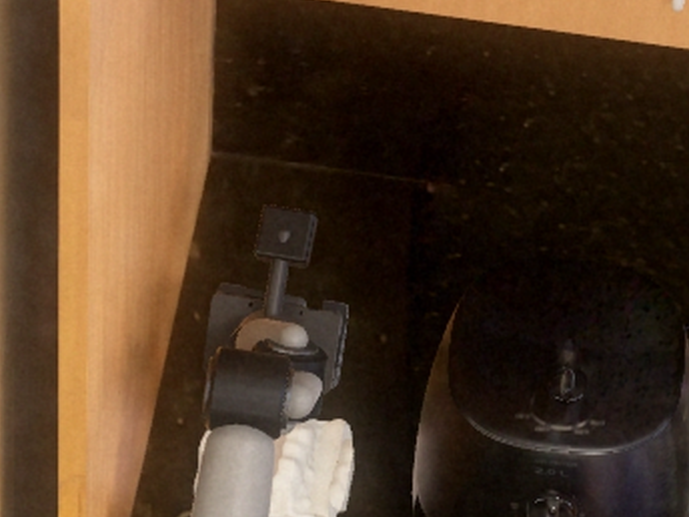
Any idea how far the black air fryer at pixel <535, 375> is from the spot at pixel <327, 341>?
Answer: 0.5 ft
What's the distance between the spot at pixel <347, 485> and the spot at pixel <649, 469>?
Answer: 1.1 ft
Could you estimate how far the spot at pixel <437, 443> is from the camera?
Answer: 14.5 ft
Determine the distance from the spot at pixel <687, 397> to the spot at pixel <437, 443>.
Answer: 0.7 ft
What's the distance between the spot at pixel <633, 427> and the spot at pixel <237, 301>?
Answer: 1.1 ft
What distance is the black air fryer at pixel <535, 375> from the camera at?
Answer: 14.4 ft
